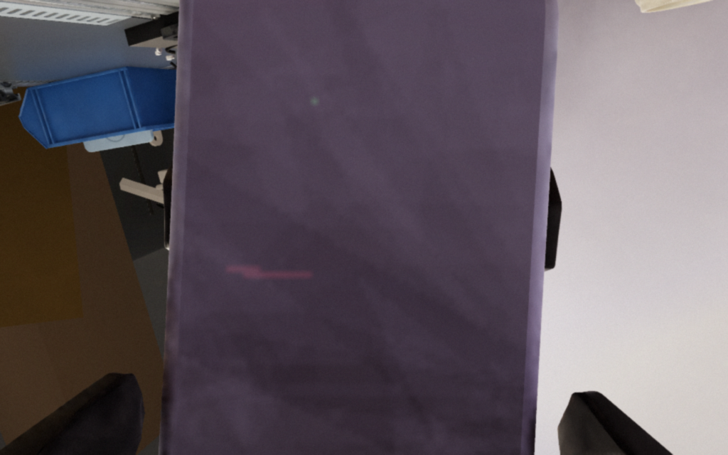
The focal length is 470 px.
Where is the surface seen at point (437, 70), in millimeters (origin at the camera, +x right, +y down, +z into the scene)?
(14, -30, 92)

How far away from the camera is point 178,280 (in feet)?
0.30

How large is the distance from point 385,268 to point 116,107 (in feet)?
2.86

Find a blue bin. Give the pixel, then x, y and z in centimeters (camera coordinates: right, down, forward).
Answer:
(86, 102), at (-48.4, -21.9, 82.7)

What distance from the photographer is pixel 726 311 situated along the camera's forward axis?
661 millimetres

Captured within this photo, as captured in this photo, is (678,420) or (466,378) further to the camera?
(678,420)

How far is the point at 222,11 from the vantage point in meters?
0.09

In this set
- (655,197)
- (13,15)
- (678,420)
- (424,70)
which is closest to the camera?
(424,70)

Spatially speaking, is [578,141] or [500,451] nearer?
[500,451]

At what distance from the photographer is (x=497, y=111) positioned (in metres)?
0.09

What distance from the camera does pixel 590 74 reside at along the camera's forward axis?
64.4cm

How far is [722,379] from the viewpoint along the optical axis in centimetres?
68.9

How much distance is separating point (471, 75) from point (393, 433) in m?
0.07

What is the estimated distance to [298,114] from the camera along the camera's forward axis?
92 mm

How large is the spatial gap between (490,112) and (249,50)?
4.8 centimetres

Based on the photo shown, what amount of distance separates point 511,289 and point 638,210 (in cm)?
67.9

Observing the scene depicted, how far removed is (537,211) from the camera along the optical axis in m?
0.09

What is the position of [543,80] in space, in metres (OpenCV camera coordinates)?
(0.035, -0.029, 0.092)
